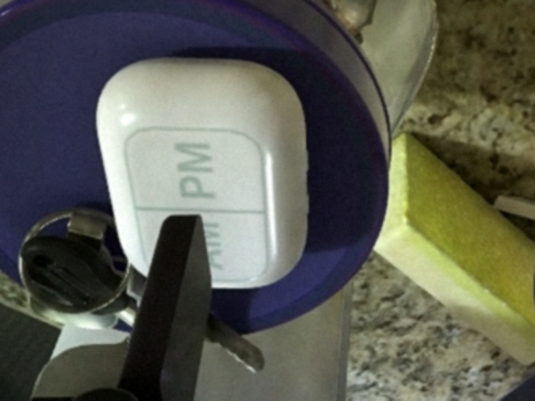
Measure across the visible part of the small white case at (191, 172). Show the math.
Actual size ~ 4.3 cm
Edge pixels: (105, 172), (306, 172)
Size in pixels = 306 - 105 = 201 px
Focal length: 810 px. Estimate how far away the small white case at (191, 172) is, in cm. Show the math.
Distance from the camera = focal length * actual size / size in pixels = 810 * 4.3 / 201 = 17.3 cm
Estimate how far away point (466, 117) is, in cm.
39.6
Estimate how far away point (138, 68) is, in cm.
16.7
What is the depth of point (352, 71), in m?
0.19
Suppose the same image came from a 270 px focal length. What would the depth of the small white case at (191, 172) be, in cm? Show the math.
Distance from the camera = focal length * actual size / size in pixels = 270 * 4.3 / 201 = 5.8 cm
